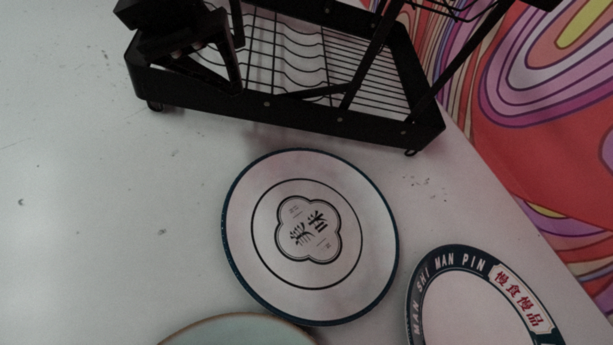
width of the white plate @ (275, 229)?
19.5cm

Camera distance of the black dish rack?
37.0cm

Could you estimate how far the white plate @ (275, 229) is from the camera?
29.6cm

